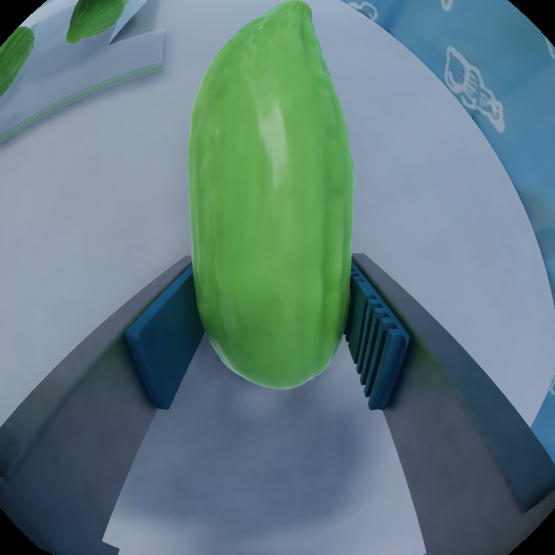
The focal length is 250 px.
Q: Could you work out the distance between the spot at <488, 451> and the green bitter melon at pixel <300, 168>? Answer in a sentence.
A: Measured in 3D, the distance from the spot at <488, 451> to the green bitter melon at pixel <300, 168> is 55 millimetres.
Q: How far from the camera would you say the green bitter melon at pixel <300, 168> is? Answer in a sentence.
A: Relative to the camera, the green bitter melon at pixel <300, 168> sits at a depth of 47 millimetres.
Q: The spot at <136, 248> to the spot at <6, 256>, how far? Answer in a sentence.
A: The distance from the spot at <136, 248> to the spot at <6, 256> is 101 millimetres.
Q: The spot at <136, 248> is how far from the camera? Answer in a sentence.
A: The camera sees the spot at <136, 248> at a depth of 104 millimetres.
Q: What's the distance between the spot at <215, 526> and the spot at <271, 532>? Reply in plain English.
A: Straight-line distance, the spot at <215, 526> to the spot at <271, 532>: 35 millimetres.
